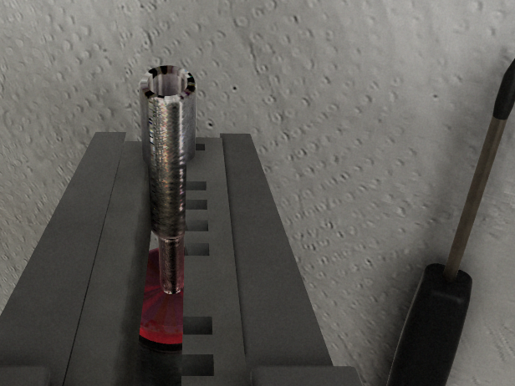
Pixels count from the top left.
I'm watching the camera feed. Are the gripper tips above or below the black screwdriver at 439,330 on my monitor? Above.
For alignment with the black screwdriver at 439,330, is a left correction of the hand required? No
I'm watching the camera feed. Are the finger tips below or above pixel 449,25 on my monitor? Below.
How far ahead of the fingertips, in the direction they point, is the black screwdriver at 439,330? Roughly 1.7 centimetres.
